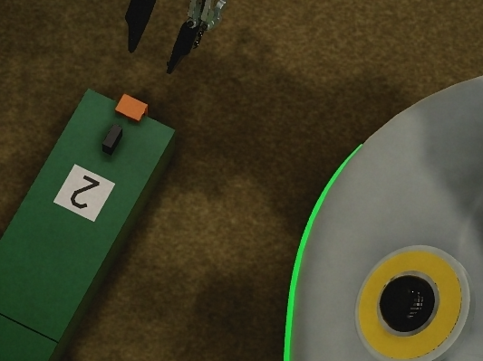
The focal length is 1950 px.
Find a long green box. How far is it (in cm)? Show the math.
Location: (112, 144)
Endpoints: (20, 203), (117, 256)
Apparent size = √((117 − 20)² + (256 − 203)²) = 111 px
True size ≈ 9.9 cm
Depth = focal length × true size ÷ apparent size = 1950 × 9.9 ÷ 111 = 173.9 cm
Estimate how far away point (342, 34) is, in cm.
184.6
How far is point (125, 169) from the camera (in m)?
1.72
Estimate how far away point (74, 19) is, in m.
1.83
